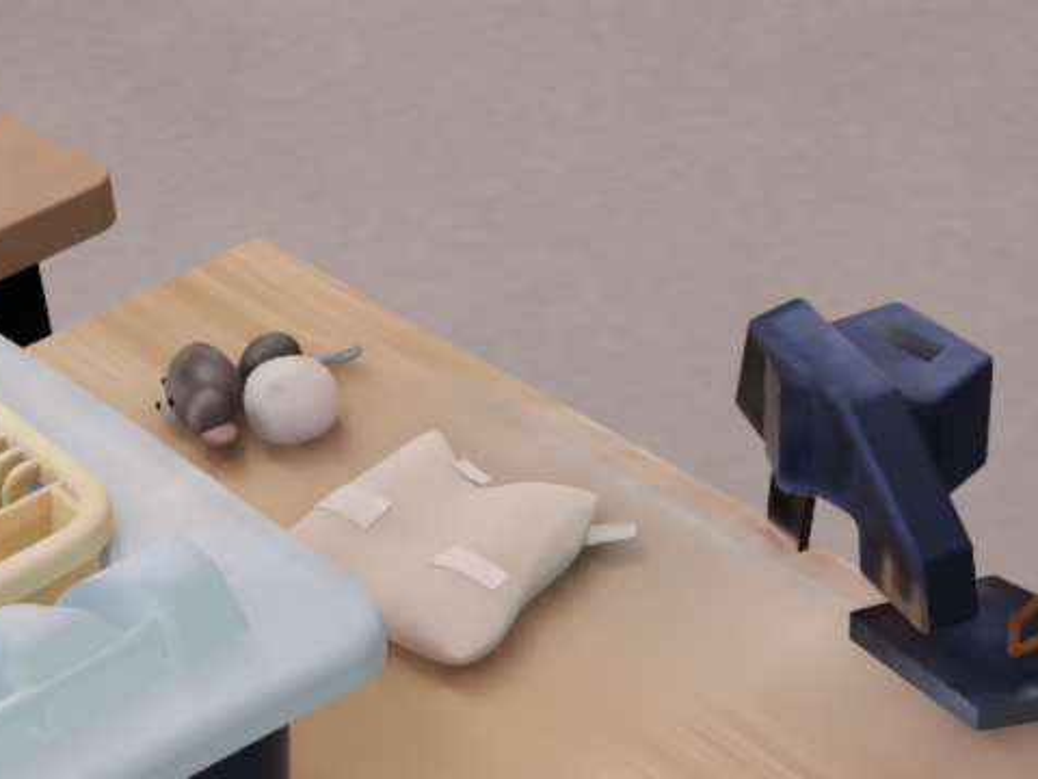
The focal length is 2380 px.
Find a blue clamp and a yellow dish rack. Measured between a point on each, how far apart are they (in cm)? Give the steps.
Blue clamp: at (889, 390), depth ≈ 61.6 cm
Yellow dish rack: at (5, 550), depth ≈ 57.3 cm
Difference in the image plane ≈ 22.4 cm
Depth difference = 61.6 − 57.3 = 4.3 cm
Straight-line distance = √(difference in the image plane² + depth difference²) = √(22.4² + 4.3²) = 22.8 cm
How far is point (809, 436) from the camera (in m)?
0.635
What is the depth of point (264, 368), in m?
0.742
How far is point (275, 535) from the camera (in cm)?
56.5
